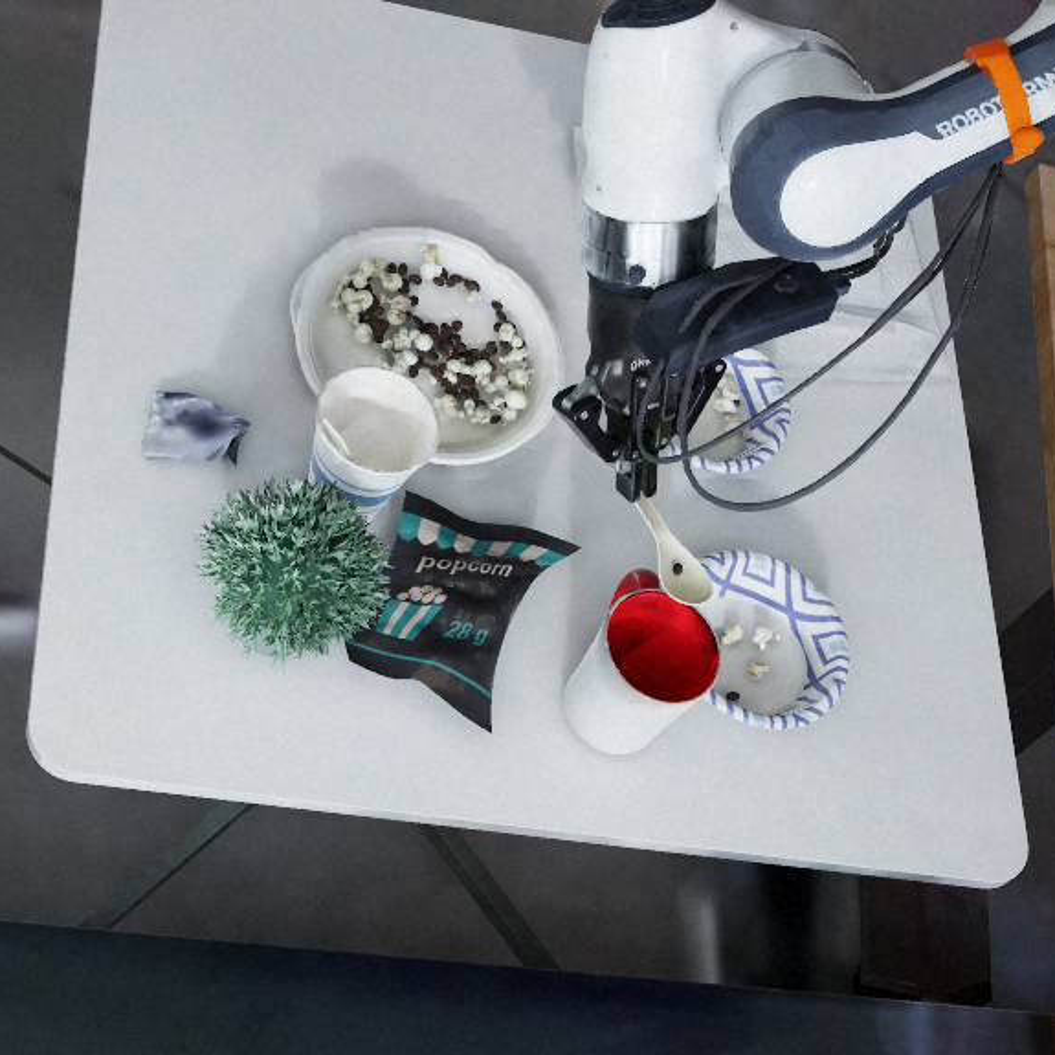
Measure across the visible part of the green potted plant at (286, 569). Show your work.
Real size ≈ 12.4 cm
Opposite edges: (215, 611), (366, 522)
Size in pixels = sqrt((366 - 215)^2 + (611 - 522)^2) = 175 px
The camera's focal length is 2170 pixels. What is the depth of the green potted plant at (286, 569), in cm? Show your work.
Depth = focal length * real size / size in pixels = 2170 * 12.4 / 175 = 153.8 cm
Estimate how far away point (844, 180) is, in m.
1.241
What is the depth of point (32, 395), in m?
2.465
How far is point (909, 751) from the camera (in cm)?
166.9
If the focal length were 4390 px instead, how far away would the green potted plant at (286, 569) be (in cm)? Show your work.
Depth = focal length * real size / size in pixels = 4390 * 12.4 / 175 = 311.1 cm
